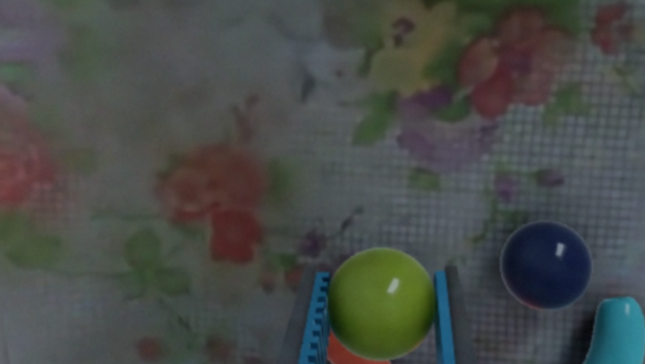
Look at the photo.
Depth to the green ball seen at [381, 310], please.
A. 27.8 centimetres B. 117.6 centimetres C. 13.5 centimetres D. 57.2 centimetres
C.
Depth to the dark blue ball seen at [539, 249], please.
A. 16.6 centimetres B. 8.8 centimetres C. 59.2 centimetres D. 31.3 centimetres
A.
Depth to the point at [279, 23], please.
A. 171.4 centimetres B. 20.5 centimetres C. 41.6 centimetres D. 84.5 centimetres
B.
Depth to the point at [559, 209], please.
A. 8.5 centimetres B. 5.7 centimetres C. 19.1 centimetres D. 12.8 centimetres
C.
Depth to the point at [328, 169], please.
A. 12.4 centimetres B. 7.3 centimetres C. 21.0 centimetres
C.
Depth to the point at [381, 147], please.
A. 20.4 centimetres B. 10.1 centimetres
A.
